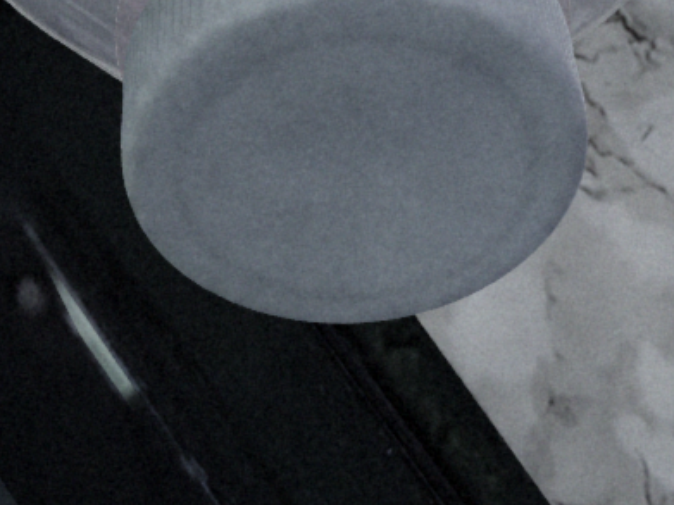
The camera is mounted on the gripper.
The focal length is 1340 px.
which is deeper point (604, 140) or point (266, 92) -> point (604, 140)
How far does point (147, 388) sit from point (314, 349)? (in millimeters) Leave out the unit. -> 60
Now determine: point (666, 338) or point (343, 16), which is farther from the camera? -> point (666, 338)
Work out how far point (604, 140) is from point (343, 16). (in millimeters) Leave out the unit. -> 293
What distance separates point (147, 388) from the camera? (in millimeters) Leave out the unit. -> 433
